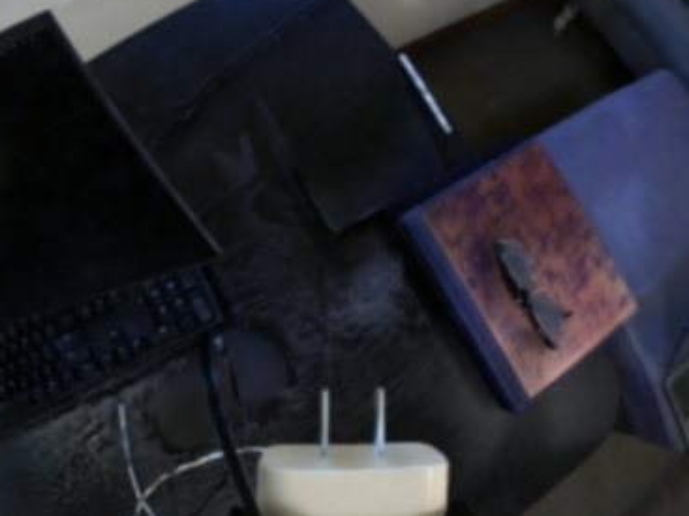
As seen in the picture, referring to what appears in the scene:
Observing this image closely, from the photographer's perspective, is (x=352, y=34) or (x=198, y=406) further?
(x=352, y=34)

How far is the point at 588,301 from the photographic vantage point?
462mm

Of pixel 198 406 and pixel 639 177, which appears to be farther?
pixel 639 177

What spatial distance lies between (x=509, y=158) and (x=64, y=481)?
638 mm

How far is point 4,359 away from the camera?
1.401 ft

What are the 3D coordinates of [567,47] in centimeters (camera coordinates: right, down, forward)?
(82.0, -73.2, 142.2)

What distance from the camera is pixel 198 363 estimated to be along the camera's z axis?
479 mm

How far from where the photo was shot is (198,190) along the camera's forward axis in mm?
512

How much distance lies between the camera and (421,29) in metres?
1.216

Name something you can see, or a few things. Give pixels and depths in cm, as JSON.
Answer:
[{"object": "reddish-brown box", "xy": [519, 361], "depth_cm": 44.8}, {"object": "flat black rectangle", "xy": [370, 154], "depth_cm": 52.1}]

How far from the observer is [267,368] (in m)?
0.483

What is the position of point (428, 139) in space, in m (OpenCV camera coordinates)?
(0.101, -0.138, 0.528)

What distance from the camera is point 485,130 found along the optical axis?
1338mm

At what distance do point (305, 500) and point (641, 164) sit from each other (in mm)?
1057

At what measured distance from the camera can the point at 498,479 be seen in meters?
0.474

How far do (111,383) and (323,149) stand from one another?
0.363 m

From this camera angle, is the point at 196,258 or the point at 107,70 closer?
the point at 196,258

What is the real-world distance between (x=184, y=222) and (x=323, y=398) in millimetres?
238
